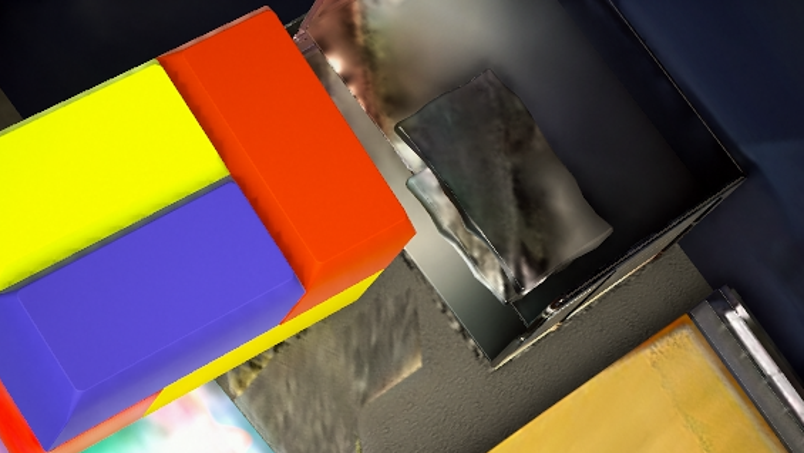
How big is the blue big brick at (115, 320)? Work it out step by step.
True span ≈ 20.1 cm
Edge pixels: (2, 383), (270, 236)
Apparent span = √((270 − 2)² + (383 − 236)²) = 306 px
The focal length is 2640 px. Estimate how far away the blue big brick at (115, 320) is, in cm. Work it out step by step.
Distance = focal length × true span / apparent span = 2640 × 20.1 / 306 = 173.4 cm
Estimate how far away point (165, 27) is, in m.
2.508
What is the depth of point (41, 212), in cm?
171.7
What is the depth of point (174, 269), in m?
1.732
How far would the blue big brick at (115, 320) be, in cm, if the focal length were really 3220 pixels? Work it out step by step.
Distance = focal length × true span / apparent span = 3220 × 20.1 / 306 = 211.5 cm
